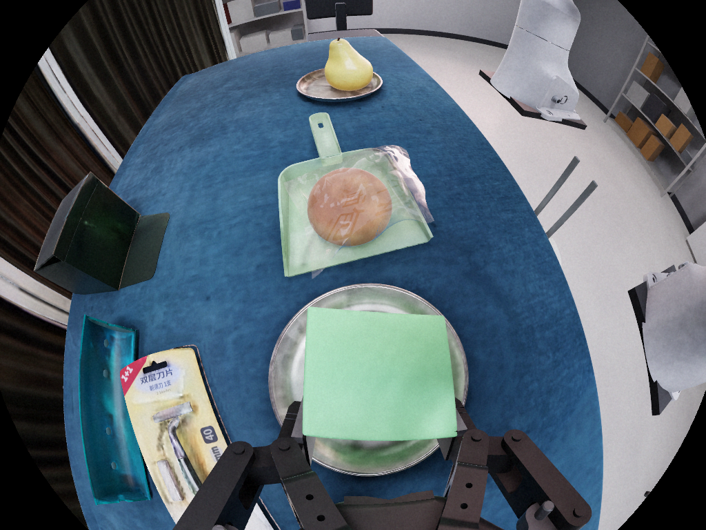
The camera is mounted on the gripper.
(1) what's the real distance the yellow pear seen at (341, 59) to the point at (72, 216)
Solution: In the real scene, the yellow pear seen at (341, 59) and the point at (72, 216) are separated by 393 millimetres, point to point.
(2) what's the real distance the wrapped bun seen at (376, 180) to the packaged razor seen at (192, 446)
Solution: In the real scene, the wrapped bun seen at (376, 180) and the packaged razor seen at (192, 446) are separated by 258 millimetres, point to point.
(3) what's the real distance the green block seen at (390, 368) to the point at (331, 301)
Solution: In the real scene, the green block seen at (390, 368) and the point at (331, 301) are separated by 91 millimetres, point to point.
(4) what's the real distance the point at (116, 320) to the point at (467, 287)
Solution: In the real scene, the point at (116, 320) and the point at (467, 287) are separated by 355 millimetres, point to point.
